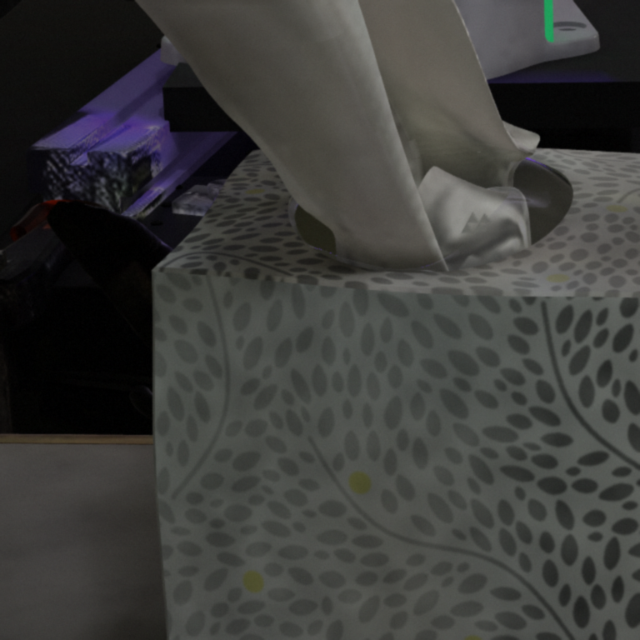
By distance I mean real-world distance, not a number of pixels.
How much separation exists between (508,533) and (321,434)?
0.159 feet

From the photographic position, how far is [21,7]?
1587mm

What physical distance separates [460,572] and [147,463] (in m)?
0.23

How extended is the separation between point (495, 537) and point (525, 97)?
478mm

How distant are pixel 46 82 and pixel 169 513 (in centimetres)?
82.5

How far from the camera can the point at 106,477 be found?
2.650 feet

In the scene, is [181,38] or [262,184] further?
[262,184]

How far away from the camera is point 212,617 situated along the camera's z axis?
62.0cm

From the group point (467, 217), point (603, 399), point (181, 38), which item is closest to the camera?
point (181, 38)

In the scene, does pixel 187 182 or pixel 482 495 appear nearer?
pixel 482 495

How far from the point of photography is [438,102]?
2.102ft

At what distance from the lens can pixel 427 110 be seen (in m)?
0.65

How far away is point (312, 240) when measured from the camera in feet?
2.27

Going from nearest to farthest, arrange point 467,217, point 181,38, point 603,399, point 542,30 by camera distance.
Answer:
1. point 181,38
2. point 603,399
3. point 467,217
4. point 542,30

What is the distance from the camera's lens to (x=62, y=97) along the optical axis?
1380 millimetres

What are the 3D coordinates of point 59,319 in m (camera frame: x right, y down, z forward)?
(-0.098, 0.000, 0.976)

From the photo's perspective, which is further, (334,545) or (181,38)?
(334,545)

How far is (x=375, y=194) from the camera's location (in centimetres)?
56.6

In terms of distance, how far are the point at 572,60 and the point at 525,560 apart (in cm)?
51.4

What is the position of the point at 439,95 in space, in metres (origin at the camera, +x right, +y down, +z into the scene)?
(0.029, -0.055, 0.639)

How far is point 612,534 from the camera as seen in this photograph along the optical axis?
588mm

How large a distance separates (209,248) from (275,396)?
3.8cm

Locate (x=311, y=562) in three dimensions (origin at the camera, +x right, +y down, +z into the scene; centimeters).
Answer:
(-0.2, 5.7, 60.9)
